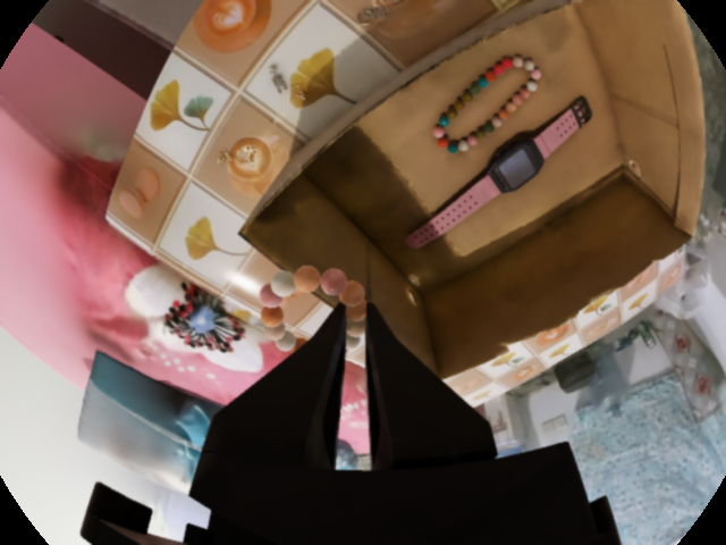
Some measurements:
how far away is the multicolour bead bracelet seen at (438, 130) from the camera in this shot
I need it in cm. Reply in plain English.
20.8 cm.
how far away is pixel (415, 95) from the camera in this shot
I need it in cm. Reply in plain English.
19.7 cm.
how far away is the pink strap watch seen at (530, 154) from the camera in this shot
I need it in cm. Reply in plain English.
21.0 cm.
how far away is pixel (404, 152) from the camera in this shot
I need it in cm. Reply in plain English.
23.1 cm.
